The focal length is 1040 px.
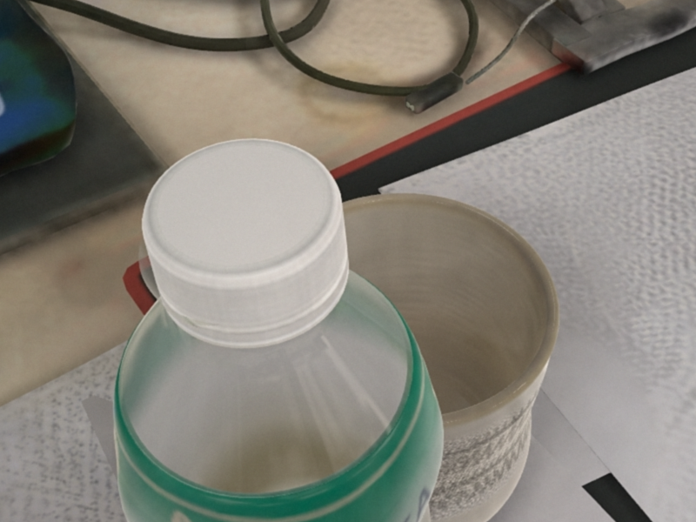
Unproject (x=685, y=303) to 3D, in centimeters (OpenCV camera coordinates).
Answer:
(13.6, 1.7, 41.6)

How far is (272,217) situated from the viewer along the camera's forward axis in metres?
0.150

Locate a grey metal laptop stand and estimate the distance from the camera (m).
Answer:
(598, 42), 0.522 m

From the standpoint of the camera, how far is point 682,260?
17.00 inches

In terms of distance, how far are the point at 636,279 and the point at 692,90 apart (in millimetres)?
133

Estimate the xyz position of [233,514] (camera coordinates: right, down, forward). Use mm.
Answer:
(-19, 42, 170)

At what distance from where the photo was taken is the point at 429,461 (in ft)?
0.639

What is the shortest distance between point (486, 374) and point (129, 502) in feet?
0.668

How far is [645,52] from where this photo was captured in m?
0.533

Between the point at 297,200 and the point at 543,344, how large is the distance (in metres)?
0.158

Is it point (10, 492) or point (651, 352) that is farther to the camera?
point (651, 352)

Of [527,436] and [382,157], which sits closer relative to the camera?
[527,436]

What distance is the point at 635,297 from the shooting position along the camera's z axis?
41.8cm

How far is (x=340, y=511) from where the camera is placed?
17.4 cm

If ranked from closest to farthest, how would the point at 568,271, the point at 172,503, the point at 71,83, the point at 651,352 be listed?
the point at 172,503 < the point at 651,352 < the point at 568,271 < the point at 71,83

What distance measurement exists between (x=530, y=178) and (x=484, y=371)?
0.124 metres

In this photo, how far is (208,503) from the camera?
0.560 feet

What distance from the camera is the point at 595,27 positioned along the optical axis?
0.531 metres
